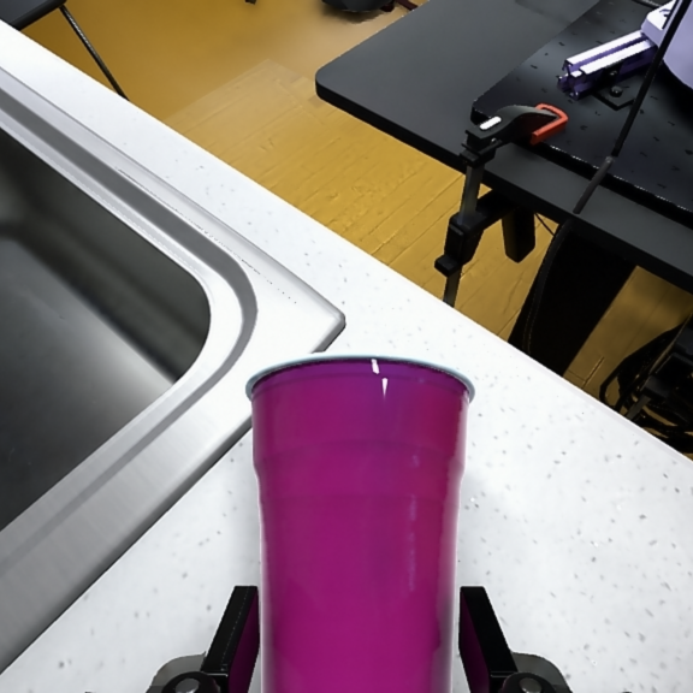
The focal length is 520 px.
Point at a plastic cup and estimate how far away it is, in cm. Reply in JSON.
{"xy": [392, 460], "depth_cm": 16.5}
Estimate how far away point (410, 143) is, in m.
0.451
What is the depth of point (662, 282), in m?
1.412
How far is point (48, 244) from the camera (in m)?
0.475
